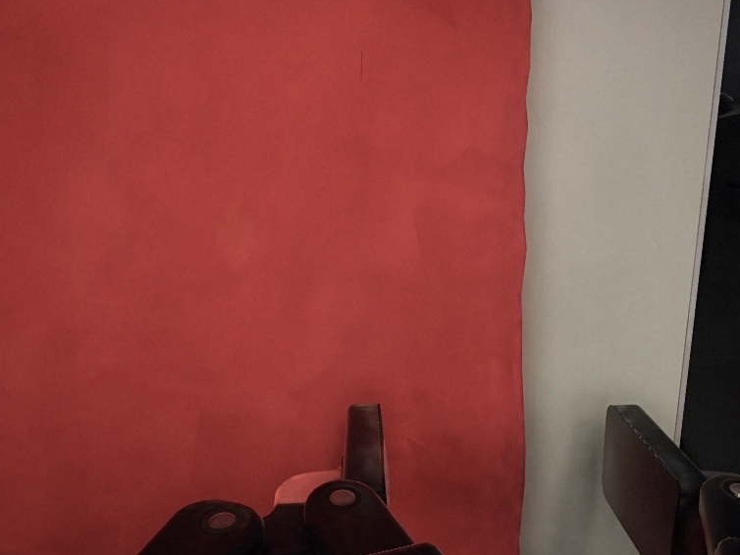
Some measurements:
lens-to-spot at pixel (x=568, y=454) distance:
18.2 centimeters
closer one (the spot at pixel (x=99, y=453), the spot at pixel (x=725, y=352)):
the spot at pixel (x=99, y=453)
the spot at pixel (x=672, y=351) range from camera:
17.6 centimeters
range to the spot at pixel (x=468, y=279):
16.7 centimeters
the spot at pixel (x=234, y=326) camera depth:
17.0 centimeters
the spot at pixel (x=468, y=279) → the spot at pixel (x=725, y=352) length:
43.2 centimeters
